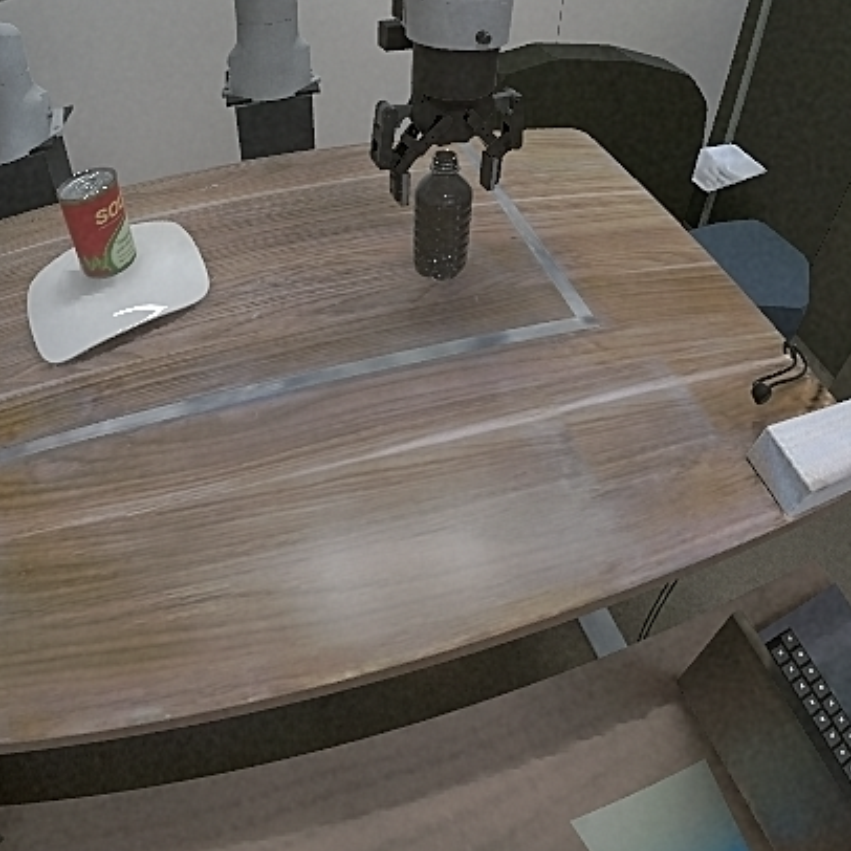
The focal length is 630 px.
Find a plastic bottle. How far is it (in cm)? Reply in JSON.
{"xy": [447, 187], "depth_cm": 56.7}
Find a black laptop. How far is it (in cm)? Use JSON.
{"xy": [839, 747], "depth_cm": 47.7}
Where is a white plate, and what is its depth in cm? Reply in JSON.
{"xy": [86, 313], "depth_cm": 53.1}
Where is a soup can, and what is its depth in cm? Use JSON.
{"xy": [80, 200], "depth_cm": 48.4}
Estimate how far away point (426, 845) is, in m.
0.42
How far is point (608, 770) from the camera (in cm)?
47.5
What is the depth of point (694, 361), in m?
0.61
